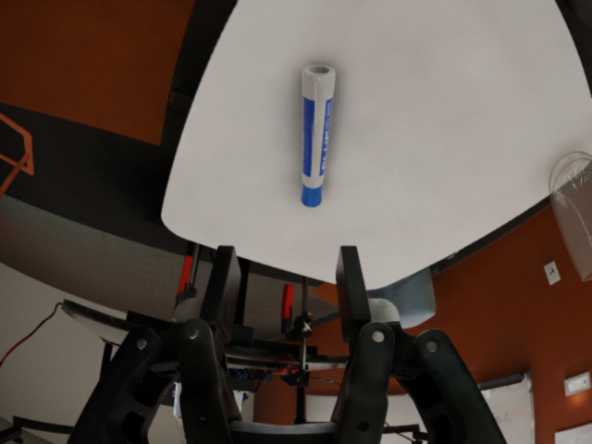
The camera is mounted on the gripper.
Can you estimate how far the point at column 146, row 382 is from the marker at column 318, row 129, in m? about 0.160m
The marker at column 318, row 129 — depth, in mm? about 157mm
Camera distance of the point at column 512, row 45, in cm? about 10.2cm
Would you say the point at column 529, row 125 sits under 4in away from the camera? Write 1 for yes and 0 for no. 0
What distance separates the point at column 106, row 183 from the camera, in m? about 1.118m
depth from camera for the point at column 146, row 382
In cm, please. about 7.8cm
